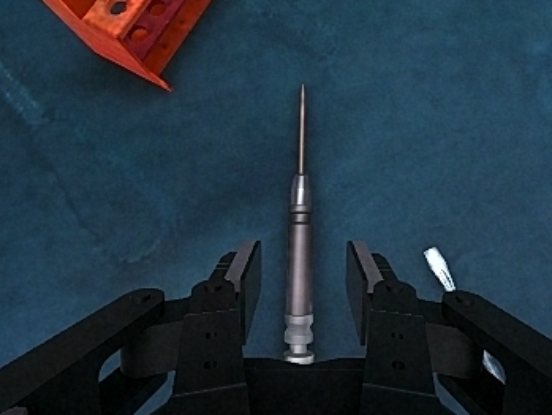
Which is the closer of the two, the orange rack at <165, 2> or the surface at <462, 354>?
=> Going with the surface at <462, 354>.
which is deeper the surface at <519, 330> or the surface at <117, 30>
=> That's the surface at <117, 30>.
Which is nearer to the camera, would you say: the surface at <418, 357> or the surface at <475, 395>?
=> The surface at <418, 357> is in front.
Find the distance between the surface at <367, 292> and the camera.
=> About 0.117 metres from the camera.
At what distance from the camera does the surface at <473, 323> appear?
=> The camera is 0.091 metres from the surface at <473, 323>.
